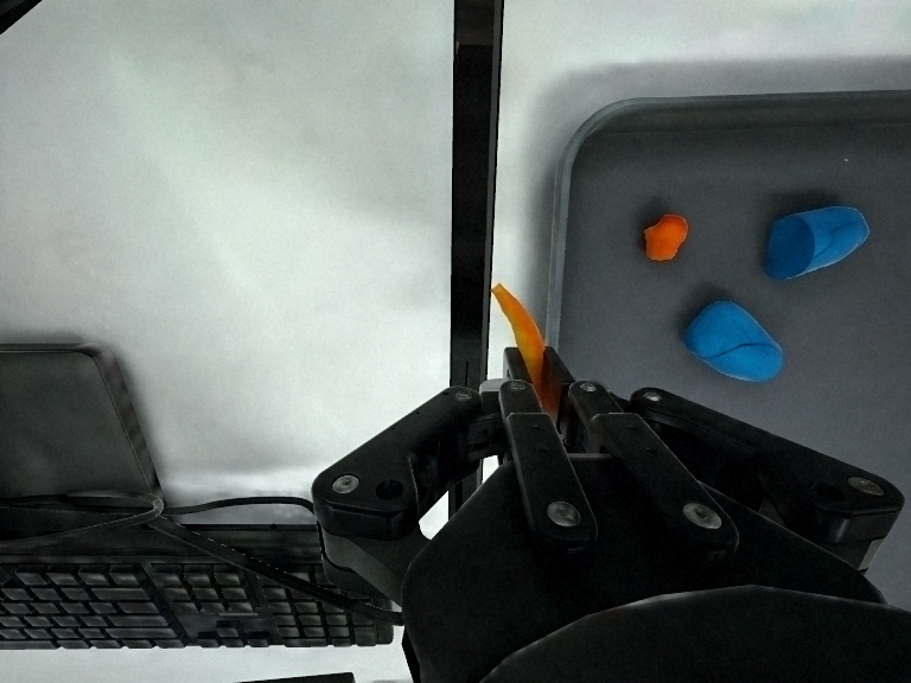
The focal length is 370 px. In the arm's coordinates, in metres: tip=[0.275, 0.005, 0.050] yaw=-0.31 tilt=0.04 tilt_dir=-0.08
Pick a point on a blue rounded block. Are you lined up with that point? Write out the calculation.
Blue rounded block: pixel (733, 333)
Where the gripper would land: (508, 329)
Error right in the image ~ 0.117 m
Error up in the image ~ 0.006 m
Image right, in the arm's axes = (cos(yaw), sin(yaw)) = (cos(-0.31), sin(-0.31)) = (0.952, -0.305)
Image up, in the arm's axes = (-sin(yaw), cos(yaw)) = (0.305, 0.952)
Move = error right * image right + error up * image up = 0.117 * (0.952, -0.305) + 0.006 * (0.305, 0.952) = (0.113, -0.030) m
Goal = tip + move = (0.275, 0.005) + (0.113, -0.030) = (0.388, -0.025) m
Distance to move = sqrt(0.113**2 + (-0.030)**2) = 0.117 m
Lined up (within 0.02 m)? 0.117 >= 0.02, so no
